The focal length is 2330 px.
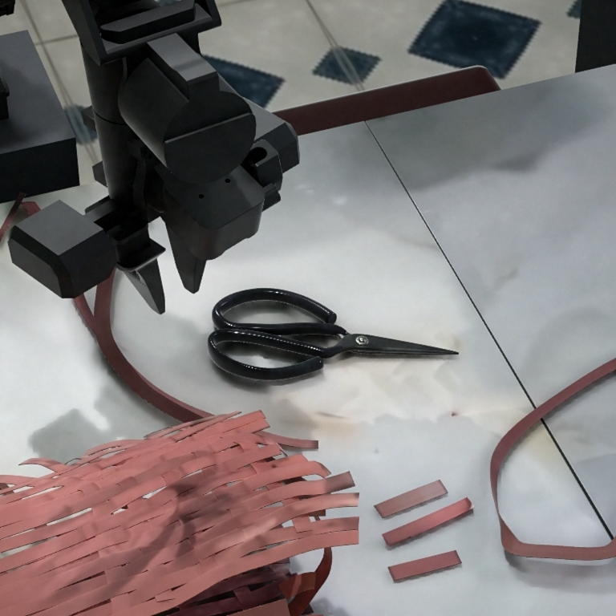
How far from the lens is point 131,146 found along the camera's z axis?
135.8cm

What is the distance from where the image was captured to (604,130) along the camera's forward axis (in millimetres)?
1719

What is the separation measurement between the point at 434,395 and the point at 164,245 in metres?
0.235

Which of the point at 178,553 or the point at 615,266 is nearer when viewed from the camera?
the point at 178,553

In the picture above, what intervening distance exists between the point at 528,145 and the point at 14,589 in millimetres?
614

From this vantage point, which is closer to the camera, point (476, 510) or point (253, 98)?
point (476, 510)

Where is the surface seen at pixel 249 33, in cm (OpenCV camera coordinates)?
(-6.5, -30.7, 260.8)

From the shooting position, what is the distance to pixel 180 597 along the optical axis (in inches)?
49.04

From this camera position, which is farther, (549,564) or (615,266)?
(615,266)

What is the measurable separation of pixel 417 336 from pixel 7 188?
356 millimetres

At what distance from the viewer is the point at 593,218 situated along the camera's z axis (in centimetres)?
164.8

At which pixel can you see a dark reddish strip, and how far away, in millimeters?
(131,378), 1521 millimeters

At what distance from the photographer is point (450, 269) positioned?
1.609 meters

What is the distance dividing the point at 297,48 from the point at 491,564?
1257 mm

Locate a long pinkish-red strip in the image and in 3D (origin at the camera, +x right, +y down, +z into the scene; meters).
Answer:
[548, 549], at (0.145, 0.146, 1.407)

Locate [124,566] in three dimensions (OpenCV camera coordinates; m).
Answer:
(-0.099, 0.140, 1.265)

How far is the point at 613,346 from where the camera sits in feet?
5.099

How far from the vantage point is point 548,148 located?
67.08 inches

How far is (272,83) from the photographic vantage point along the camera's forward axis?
254.1 centimetres

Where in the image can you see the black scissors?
[379, 343]
